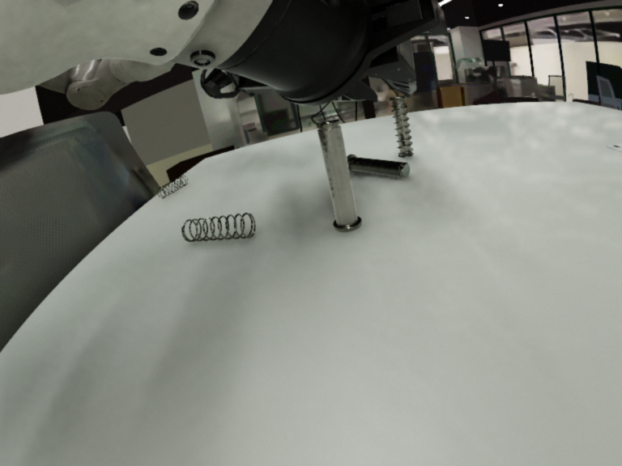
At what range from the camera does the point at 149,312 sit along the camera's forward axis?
0.408ft

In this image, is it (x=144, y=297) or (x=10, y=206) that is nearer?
(x=144, y=297)

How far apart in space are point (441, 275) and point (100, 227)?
0.359 m

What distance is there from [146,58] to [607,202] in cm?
25.1

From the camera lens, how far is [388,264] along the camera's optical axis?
12.1 cm

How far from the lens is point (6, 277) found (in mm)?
151

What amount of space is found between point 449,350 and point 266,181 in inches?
9.85

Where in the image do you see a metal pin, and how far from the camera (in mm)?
(389, 167), 216 mm

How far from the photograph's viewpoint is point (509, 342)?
6.9cm

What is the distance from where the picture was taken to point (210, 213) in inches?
9.43

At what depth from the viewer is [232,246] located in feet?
0.562

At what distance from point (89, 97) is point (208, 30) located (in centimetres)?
59.8

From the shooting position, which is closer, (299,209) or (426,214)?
(426,214)

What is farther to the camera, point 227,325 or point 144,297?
point 144,297

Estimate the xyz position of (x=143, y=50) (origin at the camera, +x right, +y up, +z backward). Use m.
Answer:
(-0.059, 0.065, -0.077)

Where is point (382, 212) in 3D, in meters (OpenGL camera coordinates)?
(0.042, 0.012, -0.168)

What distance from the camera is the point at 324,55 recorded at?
118 mm

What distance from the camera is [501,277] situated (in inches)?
3.69
